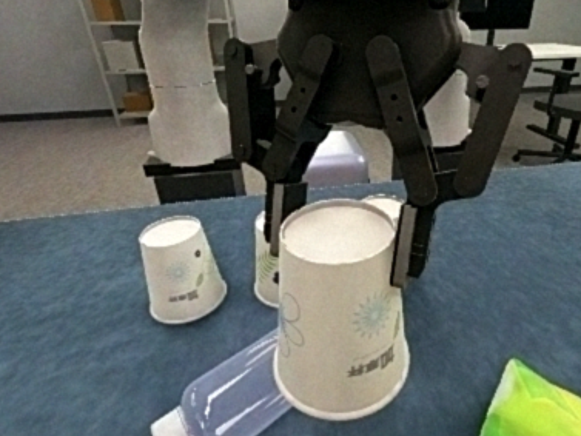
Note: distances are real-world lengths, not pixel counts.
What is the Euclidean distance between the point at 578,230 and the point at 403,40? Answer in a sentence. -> The real-world distance between the point at 578,230 and the point at 403,40 is approximately 46.2 cm.
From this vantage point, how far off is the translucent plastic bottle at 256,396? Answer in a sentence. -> Relative to the camera, the translucent plastic bottle at 256,396 sits at a depth of 25.4 cm.
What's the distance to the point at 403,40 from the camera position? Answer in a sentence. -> The point at 403,40 appears at a camera distance of 13.1 cm.
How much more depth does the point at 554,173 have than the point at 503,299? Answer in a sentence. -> Measured from the camera, the point at 554,173 sits behind the point at 503,299 by 22.1 cm.
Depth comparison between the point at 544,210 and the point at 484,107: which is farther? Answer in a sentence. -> Ranking the point at 544,210 and the point at 484,107 by depth, the farther comes out as the point at 544,210.
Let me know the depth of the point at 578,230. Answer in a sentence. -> From the lens, the point at 578,230 is about 41.9 cm away.
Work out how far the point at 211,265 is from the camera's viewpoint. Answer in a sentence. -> The photo places the point at 211,265 at a depth of 38.5 cm.
